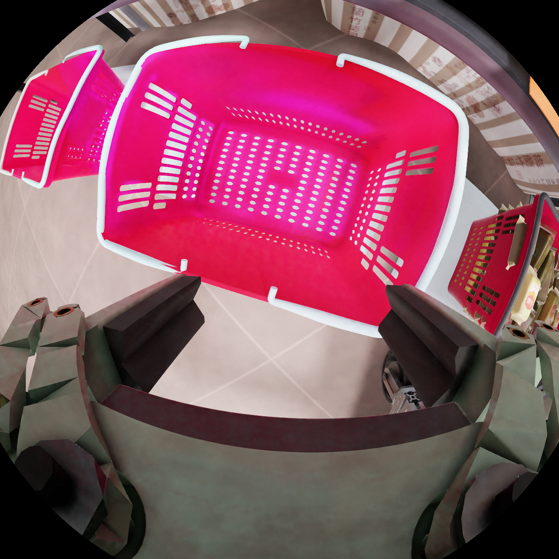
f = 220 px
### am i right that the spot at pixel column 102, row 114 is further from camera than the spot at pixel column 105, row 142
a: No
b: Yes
b

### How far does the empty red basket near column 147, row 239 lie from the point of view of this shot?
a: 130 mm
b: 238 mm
b

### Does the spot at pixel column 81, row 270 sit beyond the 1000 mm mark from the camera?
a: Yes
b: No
b

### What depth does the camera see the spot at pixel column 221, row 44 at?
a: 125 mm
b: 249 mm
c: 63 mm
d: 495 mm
a

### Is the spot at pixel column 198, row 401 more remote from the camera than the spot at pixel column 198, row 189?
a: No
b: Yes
b

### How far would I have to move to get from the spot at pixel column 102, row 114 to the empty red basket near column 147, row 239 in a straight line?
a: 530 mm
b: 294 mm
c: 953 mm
b

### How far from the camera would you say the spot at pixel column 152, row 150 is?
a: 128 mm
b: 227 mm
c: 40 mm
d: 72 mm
b

